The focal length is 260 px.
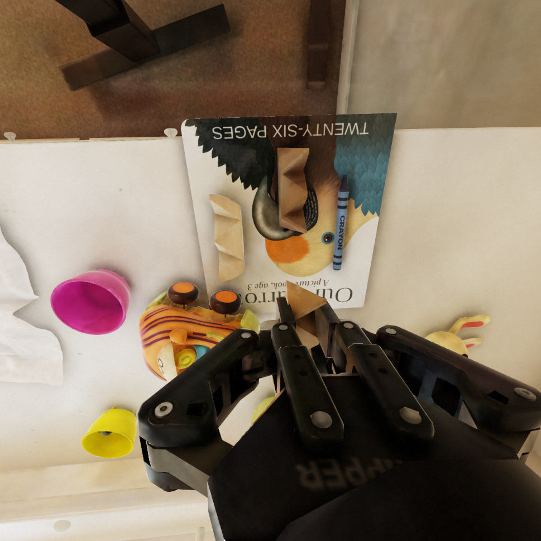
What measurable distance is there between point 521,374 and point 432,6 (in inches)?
30.28

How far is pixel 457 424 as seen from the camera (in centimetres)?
7.9

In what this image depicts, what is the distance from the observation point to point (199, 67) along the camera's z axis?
1.028 m

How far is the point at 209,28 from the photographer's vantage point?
0.895 m

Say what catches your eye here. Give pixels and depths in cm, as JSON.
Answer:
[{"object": "light tan notched block", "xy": [224, 242], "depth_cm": 21.0}, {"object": "magenta small bowl", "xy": [70, 301], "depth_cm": 24.0}, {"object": "blue writing utensil", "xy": [338, 255], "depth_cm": 24.1}, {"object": "yellow small bowl", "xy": [108, 448], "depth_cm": 33.9}]

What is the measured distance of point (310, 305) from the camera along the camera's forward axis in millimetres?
150

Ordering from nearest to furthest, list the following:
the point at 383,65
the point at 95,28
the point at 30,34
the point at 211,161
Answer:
the point at 211,161
the point at 95,28
the point at 383,65
the point at 30,34

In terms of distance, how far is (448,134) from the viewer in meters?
0.219

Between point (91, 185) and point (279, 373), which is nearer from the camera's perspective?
point (279, 373)

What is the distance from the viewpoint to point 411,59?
0.664 metres

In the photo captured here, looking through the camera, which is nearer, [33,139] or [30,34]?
[30,34]

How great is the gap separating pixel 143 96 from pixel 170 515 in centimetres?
131.8

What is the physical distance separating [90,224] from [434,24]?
812mm

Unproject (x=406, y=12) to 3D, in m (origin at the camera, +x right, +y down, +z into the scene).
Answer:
(0.350, -0.667, 0.671)

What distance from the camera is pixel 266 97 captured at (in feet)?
3.603

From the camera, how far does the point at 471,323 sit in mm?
308

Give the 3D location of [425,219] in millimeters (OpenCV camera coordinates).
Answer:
(151, -49, 254)

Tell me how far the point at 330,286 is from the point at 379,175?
111 mm
